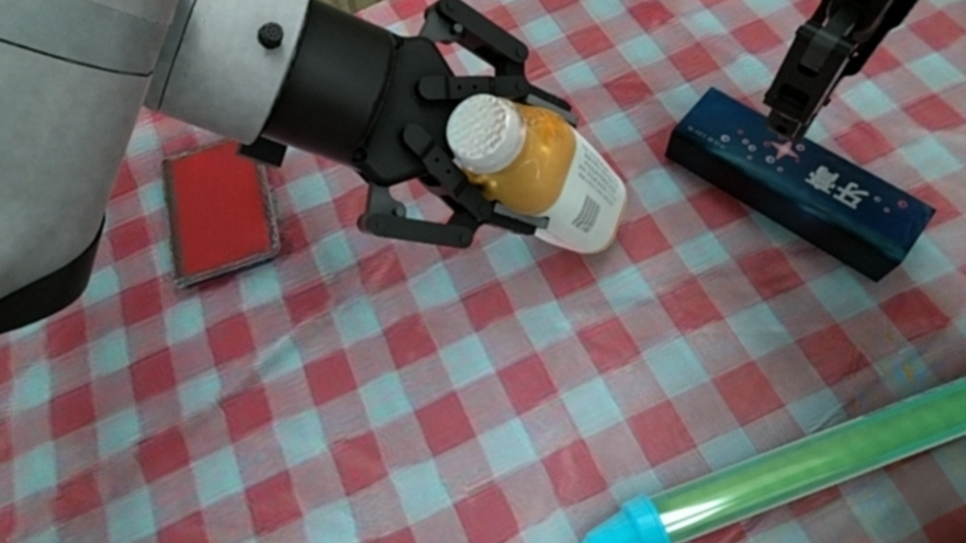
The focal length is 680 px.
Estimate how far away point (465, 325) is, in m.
0.481
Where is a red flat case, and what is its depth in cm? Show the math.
Position in the image: (201, 182)
Endpoints: (167, 223), (270, 200)
Span in the image = sqrt((270 - 167)^2 + (223 - 200)^2) = 106 px
True span: about 8.6 cm
Distance from the camera = focal length * true span / span in the image = 680 * 8.6 / 106 = 55.2 cm
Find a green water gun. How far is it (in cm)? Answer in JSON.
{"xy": [637, 535], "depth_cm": 37.6}
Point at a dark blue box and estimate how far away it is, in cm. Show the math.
Position in the image: (768, 174)
Endpoints: (774, 221), (819, 144)
Span in the image = sqrt((819 - 774)^2 + (221 - 144)^2) = 89 px
True span: about 6.0 cm
Distance from the camera = focal length * true span / span in the image = 680 * 6.0 / 89 = 45.8 cm
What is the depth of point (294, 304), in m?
0.507
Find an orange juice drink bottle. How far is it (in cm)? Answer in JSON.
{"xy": [550, 167], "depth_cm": 36.6}
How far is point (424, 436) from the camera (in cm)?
44.8
